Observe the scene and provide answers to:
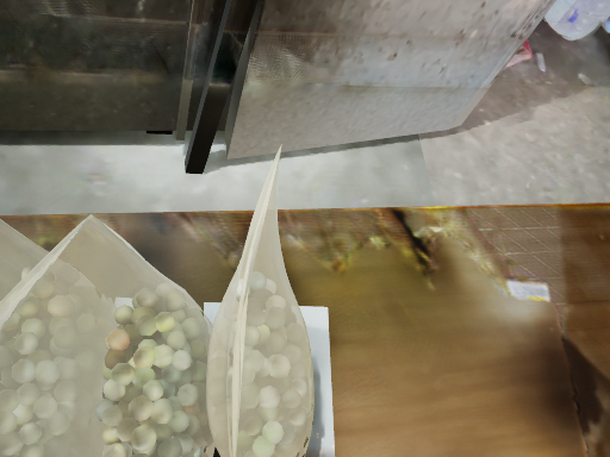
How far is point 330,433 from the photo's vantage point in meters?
0.251

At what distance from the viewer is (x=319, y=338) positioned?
26.9cm

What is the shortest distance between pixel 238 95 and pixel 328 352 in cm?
82.1

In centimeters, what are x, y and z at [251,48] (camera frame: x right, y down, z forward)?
(-7.9, -26.7, 91.2)

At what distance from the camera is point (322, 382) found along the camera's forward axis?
0.854ft

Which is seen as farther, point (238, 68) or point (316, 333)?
point (238, 68)

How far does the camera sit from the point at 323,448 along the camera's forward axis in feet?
0.815

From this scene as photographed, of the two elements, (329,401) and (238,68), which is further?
(238,68)

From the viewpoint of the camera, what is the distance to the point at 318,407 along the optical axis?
10.05 inches

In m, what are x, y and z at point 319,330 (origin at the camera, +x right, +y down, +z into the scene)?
(0.007, 0.045, 0.271)

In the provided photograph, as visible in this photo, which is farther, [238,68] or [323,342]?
[238,68]

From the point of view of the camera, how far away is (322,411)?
25.5cm

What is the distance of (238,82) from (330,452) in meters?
0.857

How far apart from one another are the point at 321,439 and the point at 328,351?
3.7 centimetres

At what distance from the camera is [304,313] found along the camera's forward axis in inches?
10.75

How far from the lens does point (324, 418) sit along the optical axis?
25.4 centimetres

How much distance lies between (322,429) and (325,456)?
0.011 metres
